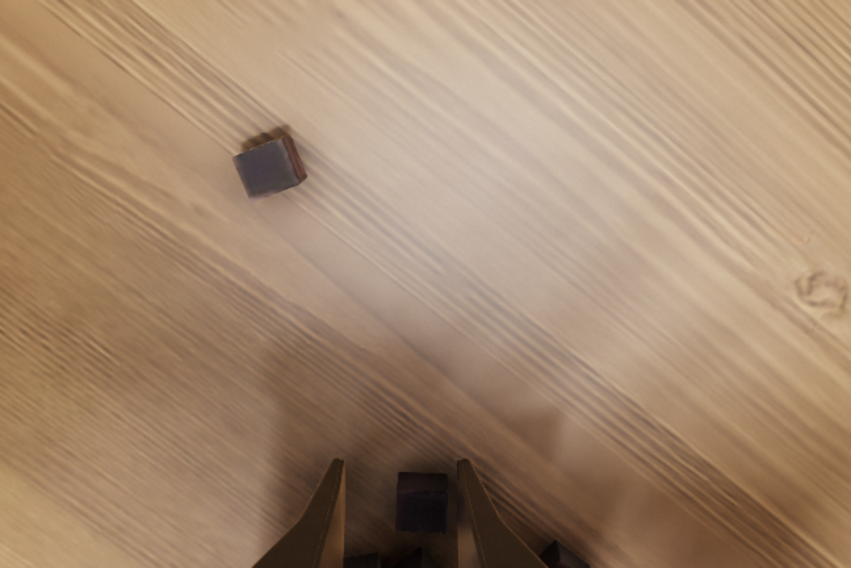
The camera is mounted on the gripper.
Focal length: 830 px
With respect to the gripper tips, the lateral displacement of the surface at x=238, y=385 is 3.9 centimetres to the left.
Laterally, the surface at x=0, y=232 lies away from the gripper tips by 9.3 centimetres to the left.
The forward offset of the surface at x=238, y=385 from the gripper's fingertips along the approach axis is 0.5 centimetres.
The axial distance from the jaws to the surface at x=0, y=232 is 0.8 centimetres.
